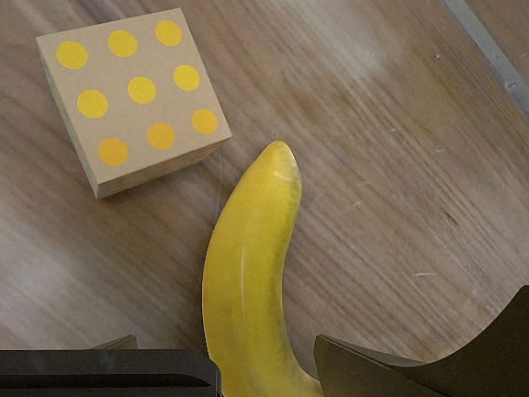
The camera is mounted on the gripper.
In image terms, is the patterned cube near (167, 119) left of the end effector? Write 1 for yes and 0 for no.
1

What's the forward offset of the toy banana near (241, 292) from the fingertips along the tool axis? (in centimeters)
2.1 centimeters

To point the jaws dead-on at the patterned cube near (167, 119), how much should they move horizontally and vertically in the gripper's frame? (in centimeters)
left 2.1 centimeters / up 8.4 centimeters

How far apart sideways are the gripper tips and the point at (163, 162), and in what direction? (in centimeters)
left 2.3 centimeters

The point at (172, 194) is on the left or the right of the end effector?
left

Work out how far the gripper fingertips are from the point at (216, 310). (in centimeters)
2.1 centimeters

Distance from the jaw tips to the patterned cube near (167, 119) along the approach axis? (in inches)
1.4 inches

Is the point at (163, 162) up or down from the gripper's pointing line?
up

